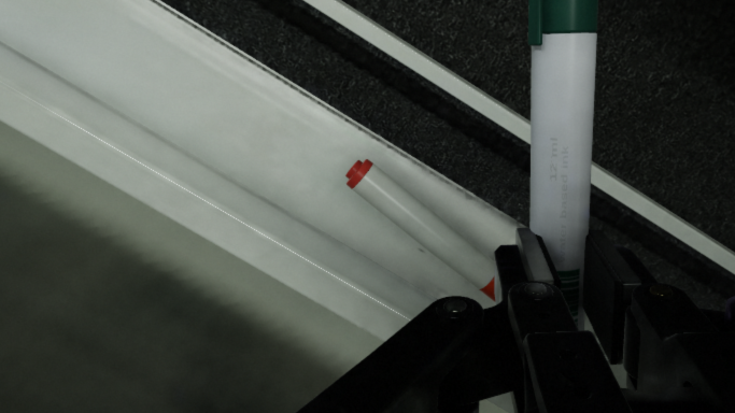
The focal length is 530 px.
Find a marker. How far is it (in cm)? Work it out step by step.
Position in the image: (551, 175)
Edges: (530, 178), (590, 181)
Size in pixels = sqrt((590 - 530)^2 + (181 - 178)^2) = 60 px
Real size: about 1.7 cm
Depth = focal length * real size / size in pixels = 530 * 1.7 / 60 = 15.0 cm
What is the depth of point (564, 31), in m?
0.137
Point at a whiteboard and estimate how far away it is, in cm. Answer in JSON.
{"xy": [218, 175], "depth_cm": 29.5}
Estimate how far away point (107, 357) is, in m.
0.484
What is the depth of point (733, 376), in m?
0.083
